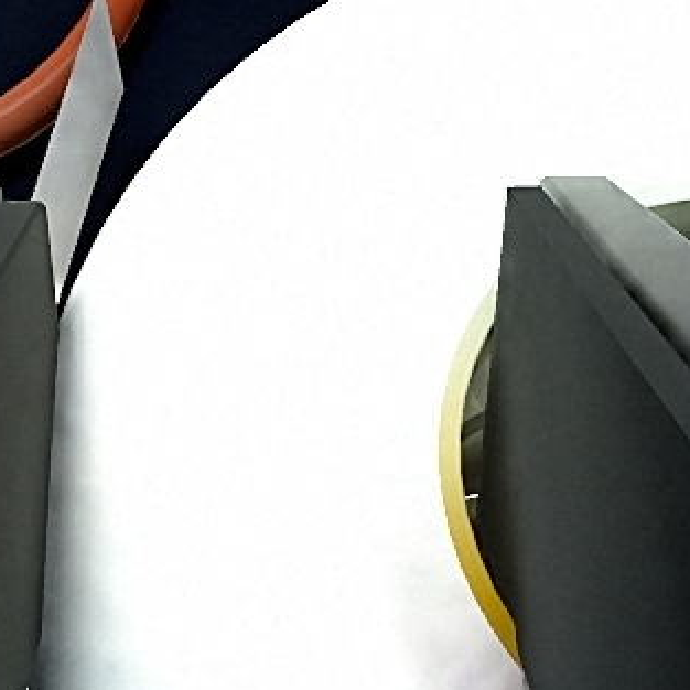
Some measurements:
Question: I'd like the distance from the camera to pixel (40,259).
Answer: approx. 0.066 m

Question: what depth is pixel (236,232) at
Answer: approx. 0.075 m

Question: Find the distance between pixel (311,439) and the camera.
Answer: approx. 0.069 m

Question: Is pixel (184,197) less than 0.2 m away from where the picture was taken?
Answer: yes

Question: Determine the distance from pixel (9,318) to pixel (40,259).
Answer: approx. 0.009 m

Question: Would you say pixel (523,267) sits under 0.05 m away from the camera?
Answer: no

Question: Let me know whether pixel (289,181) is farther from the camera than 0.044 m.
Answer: yes

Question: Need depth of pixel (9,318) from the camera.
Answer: approx. 0.057 m

